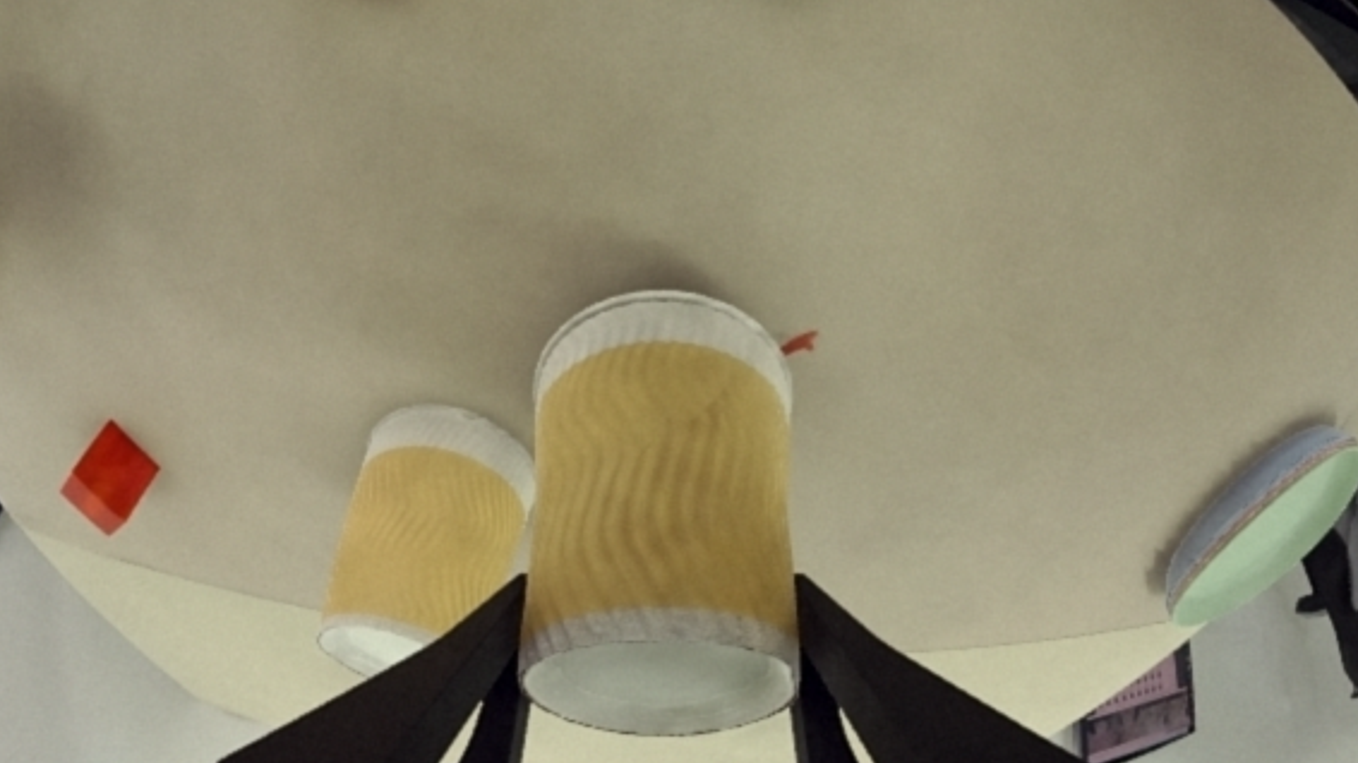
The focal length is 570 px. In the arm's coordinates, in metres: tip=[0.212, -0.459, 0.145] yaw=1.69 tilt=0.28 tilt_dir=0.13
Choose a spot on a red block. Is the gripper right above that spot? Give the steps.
Red block: pixel (123, 461)
Spot straight below the gripper: (662, 355)
Gap right in the image ≈ -0.268 m
Gap up in the image ≈ -0.040 m
Image right, in the arm's axes = (cos(yaw), sin(yaw)) = (cos(1.69), sin(1.69)) = (-0.119, 0.993)
Image up, in the arm's axes = (-sin(yaw), cos(yaw)) = (-0.993, -0.119)
Move = gap right * image right + gap up * image up = -0.268 * (-0.119, 0.993) + (-0.040) * (-0.993, -0.119) = (0.072, -0.261) m
Goal = tip + move = (0.212, -0.459) + (0.072, -0.261) = (0.284, -0.720) m
Length of the move = sqrt(0.072^2 + (-0.261)^2) = 0.271 m
Lined up (within 0.02 m)? 0.271 >= 0.02, so no
